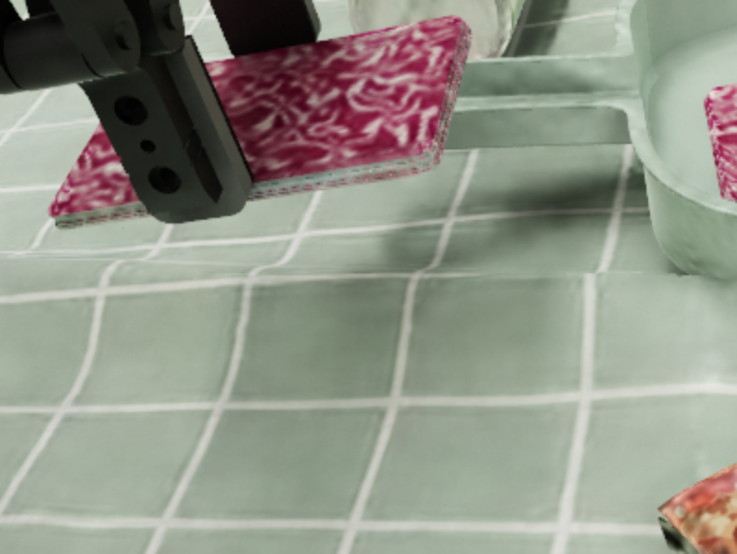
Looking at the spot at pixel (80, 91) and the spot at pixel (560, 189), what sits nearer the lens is the spot at pixel (560, 189).
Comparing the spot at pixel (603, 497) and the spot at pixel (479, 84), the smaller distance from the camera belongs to the spot at pixel (603, 497).
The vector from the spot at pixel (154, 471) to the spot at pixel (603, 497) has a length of 113 mm.
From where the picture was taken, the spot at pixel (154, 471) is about 327 mm away.
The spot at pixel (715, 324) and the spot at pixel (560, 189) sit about 83 mm from each other.
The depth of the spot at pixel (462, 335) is 324 mm.
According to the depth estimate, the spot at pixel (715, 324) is 301 mm from the camera.
